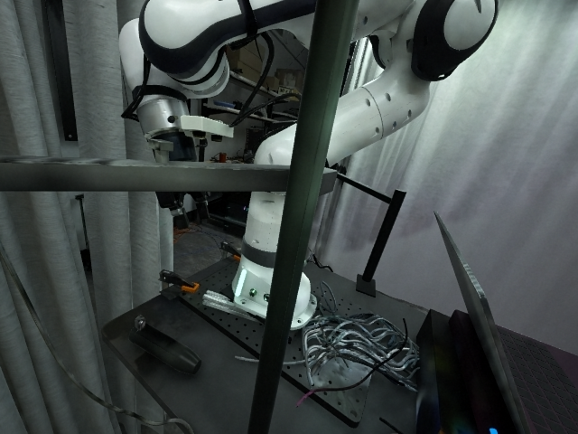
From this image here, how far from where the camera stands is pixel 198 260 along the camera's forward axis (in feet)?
7.137

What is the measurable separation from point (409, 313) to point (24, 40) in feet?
3.519

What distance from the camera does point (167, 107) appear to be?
0.377 m

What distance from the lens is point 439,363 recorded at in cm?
45.3

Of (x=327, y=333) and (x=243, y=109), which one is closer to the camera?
(x=243, y=109)

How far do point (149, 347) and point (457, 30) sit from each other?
27.49 inches

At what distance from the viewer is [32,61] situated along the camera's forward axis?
0.389 metres

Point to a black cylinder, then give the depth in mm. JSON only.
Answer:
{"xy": [140, 334], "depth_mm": 419}

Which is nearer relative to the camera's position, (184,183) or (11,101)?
(184,183)

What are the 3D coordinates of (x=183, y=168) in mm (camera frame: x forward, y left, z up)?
(177, 84, 38)

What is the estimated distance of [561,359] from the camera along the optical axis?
0.472 metres

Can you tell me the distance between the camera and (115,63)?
1.444ft

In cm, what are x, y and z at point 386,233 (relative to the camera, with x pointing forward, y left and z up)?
(76.6, -29.2, -5.3)

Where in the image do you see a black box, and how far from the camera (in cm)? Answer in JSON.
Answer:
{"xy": [441, 412], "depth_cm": 36.6}

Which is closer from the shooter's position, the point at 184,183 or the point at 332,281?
the point at 184,183

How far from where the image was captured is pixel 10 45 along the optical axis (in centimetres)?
34.5

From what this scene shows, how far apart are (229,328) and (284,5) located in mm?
571

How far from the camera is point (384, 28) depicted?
0.406m

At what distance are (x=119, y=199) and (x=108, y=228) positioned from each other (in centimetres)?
9.9
